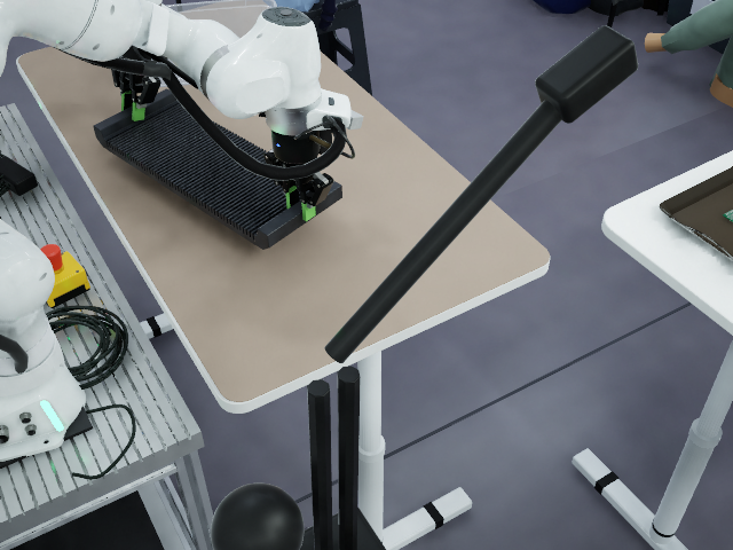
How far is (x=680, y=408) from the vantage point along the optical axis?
7.725 ft

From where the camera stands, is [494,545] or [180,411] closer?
[180,411]

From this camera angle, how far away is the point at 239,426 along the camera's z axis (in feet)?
7.619

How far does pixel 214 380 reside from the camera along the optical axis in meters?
1.273

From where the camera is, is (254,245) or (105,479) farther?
(254,245)

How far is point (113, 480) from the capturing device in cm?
131.6

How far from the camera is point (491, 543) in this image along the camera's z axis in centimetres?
206.5

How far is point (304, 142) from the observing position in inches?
51.67

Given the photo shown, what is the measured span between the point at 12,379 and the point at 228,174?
515 millimetres

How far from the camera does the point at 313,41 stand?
3.992 ft

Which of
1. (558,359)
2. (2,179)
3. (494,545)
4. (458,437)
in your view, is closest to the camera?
(2,179)

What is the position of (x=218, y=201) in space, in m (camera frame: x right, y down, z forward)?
(-0.256, -0.128, 1.481)

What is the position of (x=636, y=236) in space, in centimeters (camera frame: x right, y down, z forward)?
(49.4, -7.0, 157.0)

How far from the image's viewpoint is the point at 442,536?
2.080 meters

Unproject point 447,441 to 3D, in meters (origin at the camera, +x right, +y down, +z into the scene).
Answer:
(0.215, 0.443, 2.281)

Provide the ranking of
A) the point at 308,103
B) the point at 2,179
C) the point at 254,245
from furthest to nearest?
the point at 2,179
the point at 254,245
the point at 308,103

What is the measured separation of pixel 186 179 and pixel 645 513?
136.0cm

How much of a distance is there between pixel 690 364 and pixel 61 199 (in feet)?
5.767

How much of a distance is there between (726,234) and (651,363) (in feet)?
3.208

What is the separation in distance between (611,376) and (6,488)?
5.551ft

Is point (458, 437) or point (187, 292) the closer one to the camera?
point (187, 292)

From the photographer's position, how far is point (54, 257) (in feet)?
4.991

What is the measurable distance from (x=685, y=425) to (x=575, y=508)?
1.384 ft
